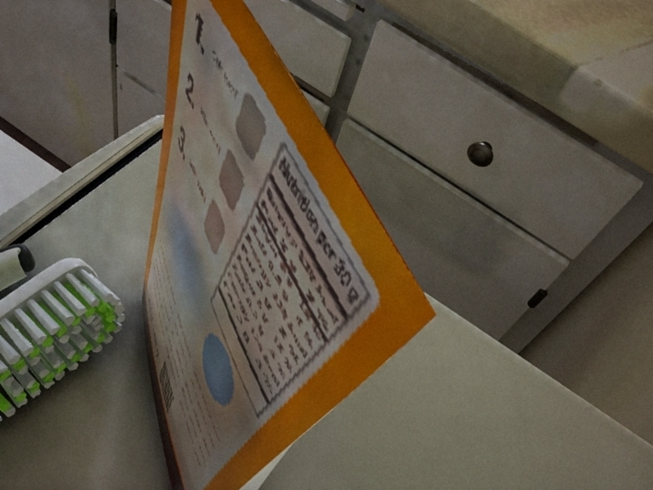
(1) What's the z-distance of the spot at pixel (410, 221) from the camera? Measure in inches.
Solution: 42.0
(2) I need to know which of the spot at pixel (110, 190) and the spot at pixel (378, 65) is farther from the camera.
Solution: spot at pixel (378, 65)
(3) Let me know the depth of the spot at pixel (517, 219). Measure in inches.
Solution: 37.2
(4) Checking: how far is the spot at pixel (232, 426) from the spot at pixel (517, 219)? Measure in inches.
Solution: 30.5
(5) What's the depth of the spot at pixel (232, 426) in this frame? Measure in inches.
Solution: 9.3
